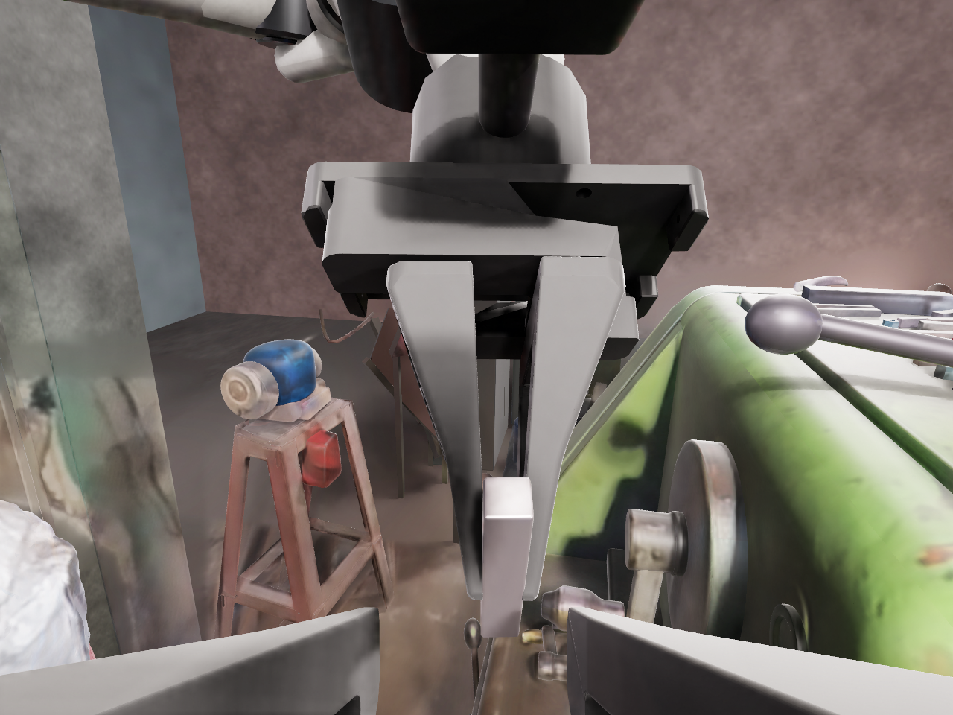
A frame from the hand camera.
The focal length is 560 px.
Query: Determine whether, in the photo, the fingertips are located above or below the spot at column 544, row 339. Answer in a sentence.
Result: In the photo, the fingertips are below the spot at column 544, row 339.
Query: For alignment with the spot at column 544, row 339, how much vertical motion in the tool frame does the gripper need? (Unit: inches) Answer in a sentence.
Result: According to the wrist camera, the spot at column 544, row 339 sits relative to the claw's center line at 2.0 inches up.
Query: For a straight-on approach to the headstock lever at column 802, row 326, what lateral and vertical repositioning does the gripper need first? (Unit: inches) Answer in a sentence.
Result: The sideways and vertical offset from the gripper's axis to the headstock lever at column 802, row 326 is 6.9 inches to the right and 2.3 inches up.
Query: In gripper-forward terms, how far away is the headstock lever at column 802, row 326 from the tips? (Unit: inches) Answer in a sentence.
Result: The remaining forward travel before the fingers are even with the headstock lever at column 802, row 326 is 8.3 inches.
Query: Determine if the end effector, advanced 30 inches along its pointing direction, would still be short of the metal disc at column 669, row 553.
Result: nope
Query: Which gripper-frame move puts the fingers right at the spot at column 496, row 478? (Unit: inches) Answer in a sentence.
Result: Measured from the fingertips in the gripper frame, the spot at column 496, row 478 lies 0.2 inches to the right, 0.9 inches up and 1.0 inches forward.
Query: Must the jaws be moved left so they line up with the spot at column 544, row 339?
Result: nope
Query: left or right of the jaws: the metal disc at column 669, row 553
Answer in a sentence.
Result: To grasp the metal disc at column 669, row 553, the jaws have to slide right.
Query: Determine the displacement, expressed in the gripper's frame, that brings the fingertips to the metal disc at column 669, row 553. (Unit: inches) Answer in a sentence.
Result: The hand-frame displacement from the fingertips to the metal disc at column 669, row 553 is 5.9 inches to the right, 4.5 inches down and 13.5 inches forward.
